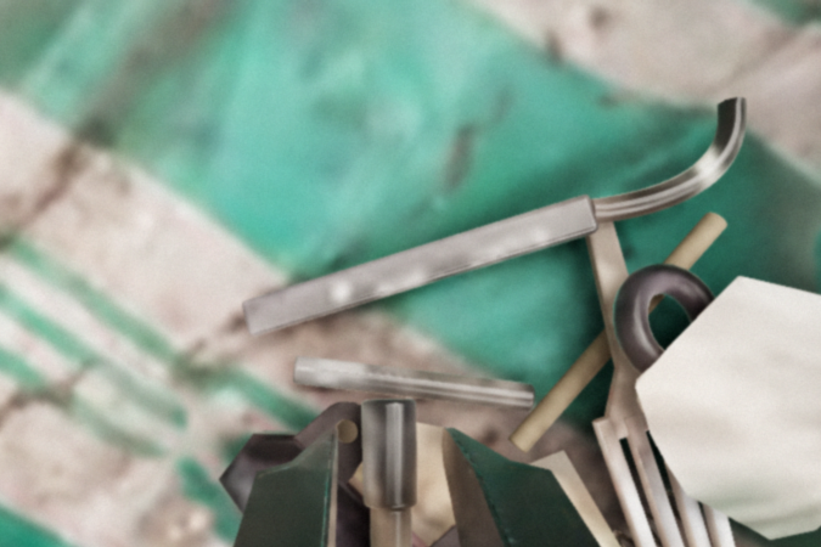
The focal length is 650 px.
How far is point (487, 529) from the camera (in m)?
0.091
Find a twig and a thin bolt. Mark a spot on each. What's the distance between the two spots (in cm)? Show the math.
Twig: pixel (560, 401), depth ≈ 15.5 cm
Thin bolt: pixel (512, 400), depth ≈ 15.4 cm
Offset across the image ≈ 1.2 cm
Depth offset = 15.5 − 15.4 = 0.1 cm
Straight-line distance = √(offset across the image² + depth offset²) = √(1.2² + 0.1²) = 1.2 cm
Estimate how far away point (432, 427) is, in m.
0.156
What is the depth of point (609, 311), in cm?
14.8
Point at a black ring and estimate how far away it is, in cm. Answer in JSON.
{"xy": [637, 288], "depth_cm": 13.8}
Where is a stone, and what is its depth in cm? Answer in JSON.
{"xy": [782, 371], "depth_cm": 13.3}
